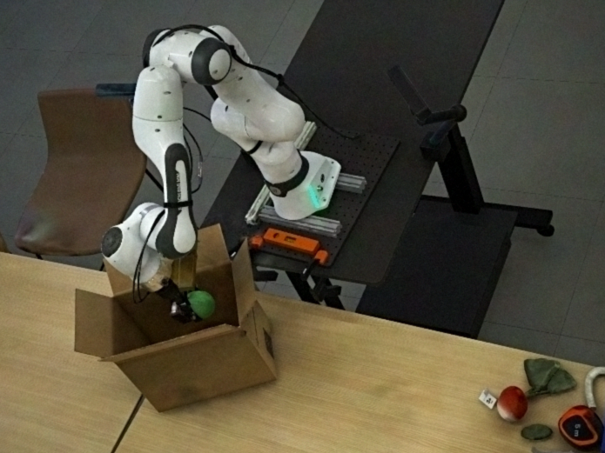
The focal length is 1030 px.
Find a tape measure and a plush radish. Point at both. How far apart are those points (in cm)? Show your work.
Tape measure: pixel (583, 436), depth ≈ 224.3 cm
Plush radish: pixel (508, 402), depth ≈ 231.9 cm
Offset in the image plane ≈ 16.0 cm
Depth offset = 231.9 − 224.3 = 7.6 cm
Total distance = √(offset in the image plane² + depth offset²) = √(16.0² + 7.6²) = 17.7 cm
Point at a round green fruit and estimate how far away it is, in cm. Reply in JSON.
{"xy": [201, 299], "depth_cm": 251.6}
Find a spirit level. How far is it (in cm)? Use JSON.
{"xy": [304, 247], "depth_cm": 273.0}
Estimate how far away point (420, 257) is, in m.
3.776
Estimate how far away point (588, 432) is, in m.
2.244
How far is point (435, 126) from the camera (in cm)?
287.6
